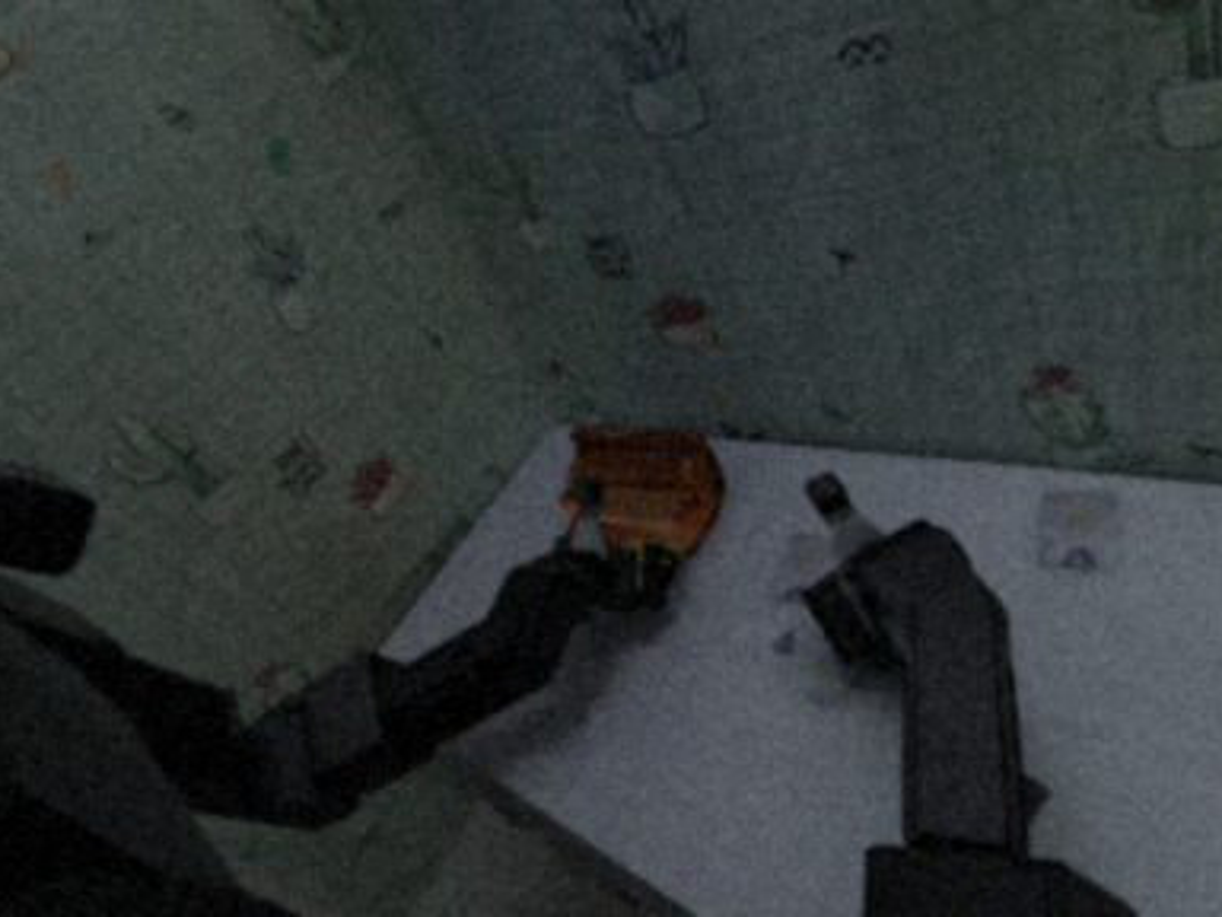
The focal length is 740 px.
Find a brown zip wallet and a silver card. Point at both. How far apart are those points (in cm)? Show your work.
Brown zip wallet: pixel (650, 485), depth ≈ 94.6 cm
Silver card: pixel (1086, 514), depth ≈ 64.6 cm
Gap across the image ≈ 33.5 cm
Depth gap = 94.6 − 64.6 = 30.0 cm
Total distance = √(gap across the image² + depth gap²) = √(33.5² + 30.0²) = 45.0 cm
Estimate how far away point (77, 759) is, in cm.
26.8
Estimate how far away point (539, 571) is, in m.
0.709
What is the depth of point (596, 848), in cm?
64.5
